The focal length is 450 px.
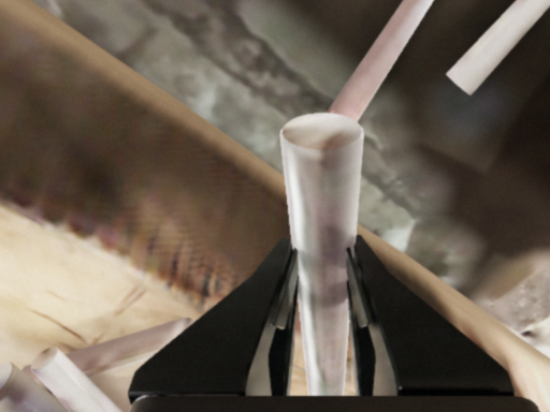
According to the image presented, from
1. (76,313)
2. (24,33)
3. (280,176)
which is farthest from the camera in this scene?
(280,176)

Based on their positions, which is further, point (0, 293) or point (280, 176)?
point (280, 176)

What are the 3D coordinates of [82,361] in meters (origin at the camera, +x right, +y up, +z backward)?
(-0.103, -0.084, -0.267)

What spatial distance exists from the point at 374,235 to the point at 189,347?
329 millimetres

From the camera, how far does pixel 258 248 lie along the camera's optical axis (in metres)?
0.300

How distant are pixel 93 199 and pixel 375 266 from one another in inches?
6.72

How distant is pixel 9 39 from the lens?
0.274 metres

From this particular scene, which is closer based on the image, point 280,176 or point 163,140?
point 163,140

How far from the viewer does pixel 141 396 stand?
84mm

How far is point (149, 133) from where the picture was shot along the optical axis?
0.984ft

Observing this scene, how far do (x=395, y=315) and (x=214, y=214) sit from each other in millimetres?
205

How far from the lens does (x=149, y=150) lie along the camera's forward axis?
290 mm

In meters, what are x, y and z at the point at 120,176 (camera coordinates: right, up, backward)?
(-0.085, 0.017, -0.264)

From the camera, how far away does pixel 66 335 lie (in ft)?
0.885

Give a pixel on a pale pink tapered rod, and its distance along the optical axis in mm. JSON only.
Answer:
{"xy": [386, 42], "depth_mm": 285}

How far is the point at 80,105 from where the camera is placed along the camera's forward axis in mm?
277

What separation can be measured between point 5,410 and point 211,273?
112 mm

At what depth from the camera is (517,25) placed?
10.53 inches
